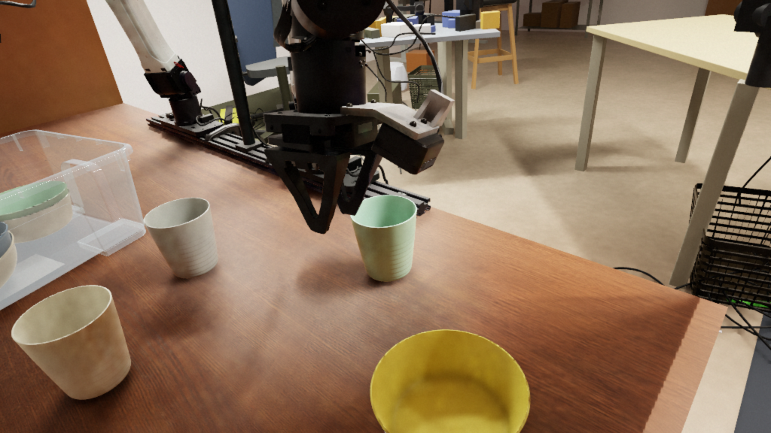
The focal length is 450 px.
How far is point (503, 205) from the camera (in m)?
2.166
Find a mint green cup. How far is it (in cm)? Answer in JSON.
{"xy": [390, 223], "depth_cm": 55.4}
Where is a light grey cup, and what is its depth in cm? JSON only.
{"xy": [178, 223], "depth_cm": 58.6}
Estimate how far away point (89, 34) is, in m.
1.324
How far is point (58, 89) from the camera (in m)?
1.311
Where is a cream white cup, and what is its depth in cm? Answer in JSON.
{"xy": [89, 338], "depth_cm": 37.9}
